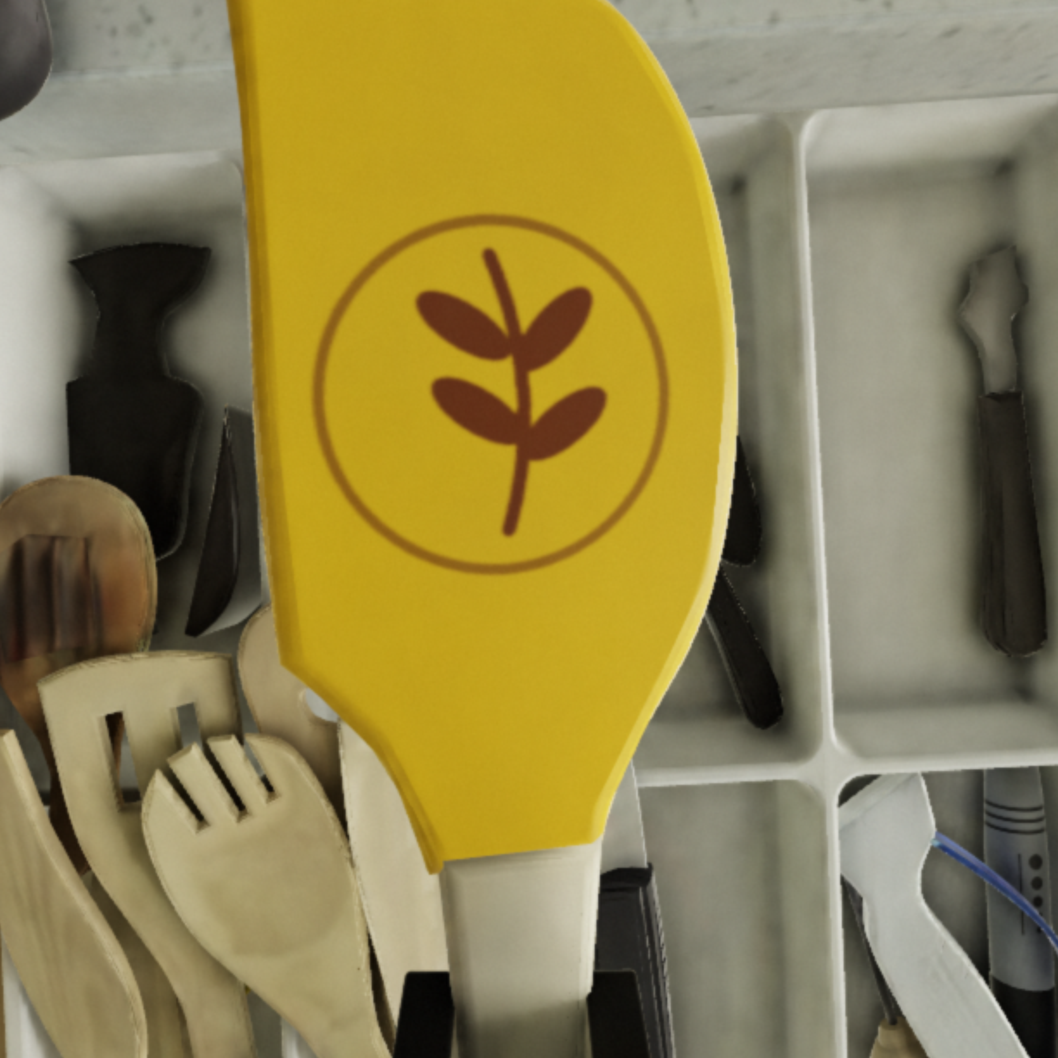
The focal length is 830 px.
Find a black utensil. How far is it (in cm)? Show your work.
Pixel: (111, 407)
Edge pixels: (65, 396), (203, 404)
Span in pixels = √((203 - 65)² + (404 - 396)²) = 138 px
True span ≈ 5.3 cm
Distance = focal length · true span / span in pixels = 830 · 5.3 / 138 = 31.9 cm
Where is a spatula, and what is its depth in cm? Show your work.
Pixel: (573, 415)
Edge pixels: (268, 574), (724, 543)
Span in pixels = √((724 - 268)² + (574 - 543)²) = 457 px
True span ≈ 5.7 cm
Distance = focal length · true span / span in pixels = 830 · 5.7 / 457 = 10.4 cm
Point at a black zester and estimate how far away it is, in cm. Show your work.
Pixel: (984, 305)
Edge pixels: (989, 254), (1012, 656)
Span in pixels = √((1012 - 989)² + (656 - 254)²) = 403 px
True span ≈ 14.8 cm
Distance = focal length · true span / span in pixels = 830 · 14.8 / 403 = 30.5 cm
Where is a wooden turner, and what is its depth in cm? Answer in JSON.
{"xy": [75, 967], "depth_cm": 28.0}
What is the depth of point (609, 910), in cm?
28.0
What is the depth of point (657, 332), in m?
0.104
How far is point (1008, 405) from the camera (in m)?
0.303
